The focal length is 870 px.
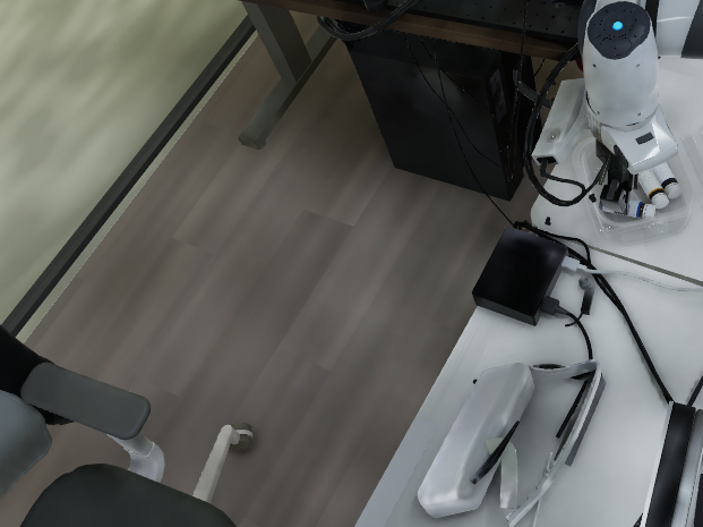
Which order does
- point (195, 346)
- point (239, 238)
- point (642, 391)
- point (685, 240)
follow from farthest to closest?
point (239, 238) → point (195, 346) → point (685, 240) → point (642, 391)

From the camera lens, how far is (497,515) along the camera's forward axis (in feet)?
3.609

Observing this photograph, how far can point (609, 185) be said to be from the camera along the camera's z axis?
1.206 meters

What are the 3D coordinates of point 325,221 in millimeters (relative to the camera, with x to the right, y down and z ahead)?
(-70, -114, 2362)

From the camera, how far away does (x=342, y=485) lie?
76.68 inches

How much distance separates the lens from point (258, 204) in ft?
8.078

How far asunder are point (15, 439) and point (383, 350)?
2.856 feet

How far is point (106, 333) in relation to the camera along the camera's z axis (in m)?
2.366

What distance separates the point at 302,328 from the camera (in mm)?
2200

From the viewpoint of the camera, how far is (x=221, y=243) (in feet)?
7.955

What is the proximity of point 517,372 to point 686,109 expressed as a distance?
21.29 inches

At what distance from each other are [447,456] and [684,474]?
485mm

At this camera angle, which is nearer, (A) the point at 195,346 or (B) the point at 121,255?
(A) the point at 195,346

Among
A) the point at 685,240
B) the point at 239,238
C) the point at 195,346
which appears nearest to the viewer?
the point at 685,240

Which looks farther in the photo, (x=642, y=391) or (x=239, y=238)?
(x=239, y=238)

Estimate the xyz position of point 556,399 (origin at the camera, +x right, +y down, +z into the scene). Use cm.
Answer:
(27.6, 18.3, 115.9)

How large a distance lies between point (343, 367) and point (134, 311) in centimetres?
64.7

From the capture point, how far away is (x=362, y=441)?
199.0 cm

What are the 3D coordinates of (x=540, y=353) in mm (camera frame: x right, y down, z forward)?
(264, 124, 1200)

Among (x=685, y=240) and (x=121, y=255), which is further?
(x=121, y=255)

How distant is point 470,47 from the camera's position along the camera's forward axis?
1926 mm

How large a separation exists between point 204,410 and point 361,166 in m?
0.798

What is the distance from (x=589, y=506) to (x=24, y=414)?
0.986 meters
